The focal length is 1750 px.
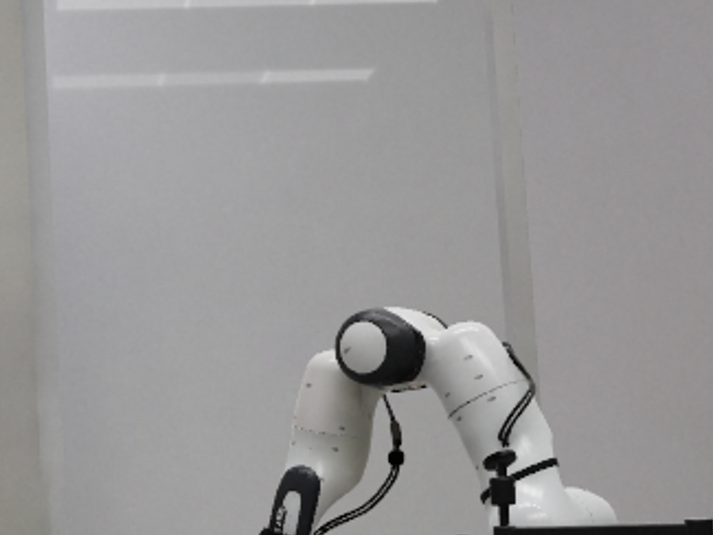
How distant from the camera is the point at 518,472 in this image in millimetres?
2202

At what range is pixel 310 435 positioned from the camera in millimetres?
2364

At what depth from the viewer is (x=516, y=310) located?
157.12 inches

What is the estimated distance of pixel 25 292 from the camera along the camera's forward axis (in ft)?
12.456

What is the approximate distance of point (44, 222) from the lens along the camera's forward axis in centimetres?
381.3

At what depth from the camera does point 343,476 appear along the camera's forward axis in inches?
92.78

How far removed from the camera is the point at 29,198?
381.2cm

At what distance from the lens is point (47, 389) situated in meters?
3.777
